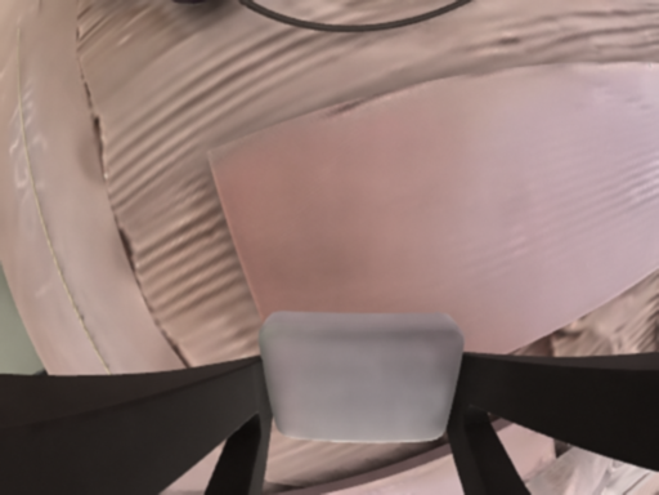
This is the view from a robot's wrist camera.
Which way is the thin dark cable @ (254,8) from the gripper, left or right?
left
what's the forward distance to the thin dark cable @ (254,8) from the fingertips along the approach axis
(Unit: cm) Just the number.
3.6
